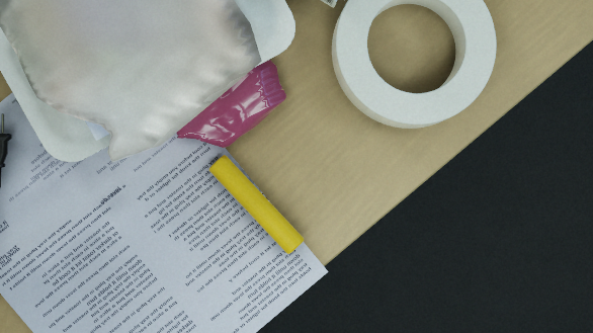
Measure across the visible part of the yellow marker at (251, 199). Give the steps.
True size ≈ 9.7 cm
Edges: (215, 161), (297, 247)
Apparent size = √((297 − 215)² + (247 − 161)²) = 119 px
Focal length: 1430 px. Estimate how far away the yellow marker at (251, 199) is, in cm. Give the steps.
Distance from the camera = focal length × true size / apparent size = 1430 × 9.7 / 119 = 116.6 cm
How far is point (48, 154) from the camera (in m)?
1.168
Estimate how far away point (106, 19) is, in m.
1.061
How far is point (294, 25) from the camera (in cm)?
113.8
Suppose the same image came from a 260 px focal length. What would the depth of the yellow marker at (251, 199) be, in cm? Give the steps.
Distance from the camera = focal length × true size / apparent size = 260 × 9.7 / 119 = 21.2 cm
